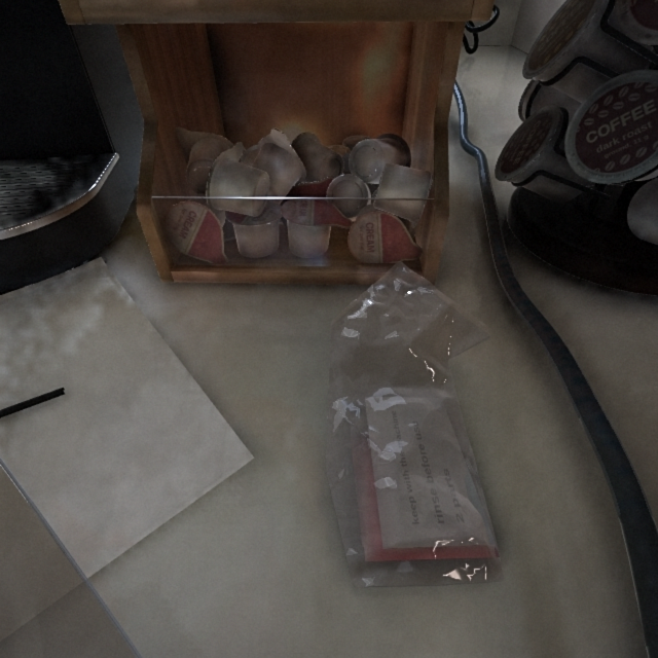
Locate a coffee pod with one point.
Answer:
[522, 148]

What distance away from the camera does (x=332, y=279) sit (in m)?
0.248

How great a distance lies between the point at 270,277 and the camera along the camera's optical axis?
24.9cm

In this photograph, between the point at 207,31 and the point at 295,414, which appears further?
the point at 207,31

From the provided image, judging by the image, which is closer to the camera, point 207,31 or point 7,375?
point 7,375

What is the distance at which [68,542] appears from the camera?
14.4 cm

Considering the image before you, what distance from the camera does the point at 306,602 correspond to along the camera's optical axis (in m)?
0.132

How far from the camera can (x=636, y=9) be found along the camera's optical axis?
171mm

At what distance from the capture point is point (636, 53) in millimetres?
209

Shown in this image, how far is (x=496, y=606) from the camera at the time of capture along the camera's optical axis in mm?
131

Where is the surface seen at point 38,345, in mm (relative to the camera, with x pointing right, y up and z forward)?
(-151, -9, 214)

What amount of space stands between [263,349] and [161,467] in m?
0.074

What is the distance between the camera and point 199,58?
29.2cm

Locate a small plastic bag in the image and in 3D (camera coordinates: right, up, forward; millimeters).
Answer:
[416, 430], at (34, -39, 160)

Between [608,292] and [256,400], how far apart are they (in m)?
0.214

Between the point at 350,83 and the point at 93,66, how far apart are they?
0.186m

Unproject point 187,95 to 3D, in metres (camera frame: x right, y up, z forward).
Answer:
(-0.093, 0.154, 0.271)

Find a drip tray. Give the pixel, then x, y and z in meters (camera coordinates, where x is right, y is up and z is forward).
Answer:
(49, 200), at (-0.173, 0.079, 0.254)

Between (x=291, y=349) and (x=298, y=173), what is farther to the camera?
(x=298, y=173)

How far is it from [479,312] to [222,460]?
0.158 meters
